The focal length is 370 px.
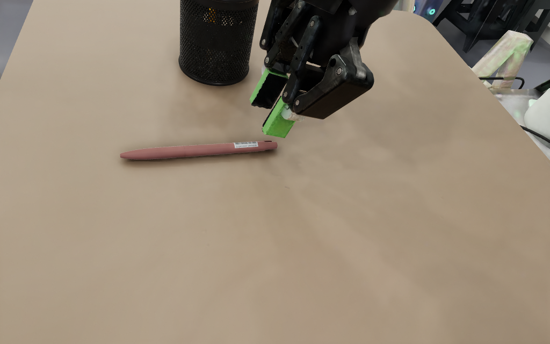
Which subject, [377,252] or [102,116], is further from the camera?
[102,116]

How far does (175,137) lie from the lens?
35.8cm

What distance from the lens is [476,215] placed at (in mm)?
368

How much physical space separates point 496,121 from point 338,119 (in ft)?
0.73

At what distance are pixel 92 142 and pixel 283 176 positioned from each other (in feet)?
0.57

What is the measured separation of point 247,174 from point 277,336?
144 mm

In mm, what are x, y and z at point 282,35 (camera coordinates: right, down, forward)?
(6, -109, 300)

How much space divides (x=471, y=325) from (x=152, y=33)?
455 millimetres

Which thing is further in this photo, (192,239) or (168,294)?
(192,239)

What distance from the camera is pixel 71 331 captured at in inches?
9.21

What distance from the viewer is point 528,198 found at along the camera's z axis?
1.313 ft

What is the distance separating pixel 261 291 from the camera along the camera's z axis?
27.5 centimetres

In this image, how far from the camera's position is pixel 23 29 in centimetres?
41.9

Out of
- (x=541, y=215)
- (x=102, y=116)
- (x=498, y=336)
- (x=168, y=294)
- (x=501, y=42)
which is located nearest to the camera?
(x=168, y=294)

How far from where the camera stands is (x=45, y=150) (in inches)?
12.55

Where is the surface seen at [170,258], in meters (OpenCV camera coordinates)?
(-0.077, 0.064, 0.278)

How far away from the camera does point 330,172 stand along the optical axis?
1.207 feet
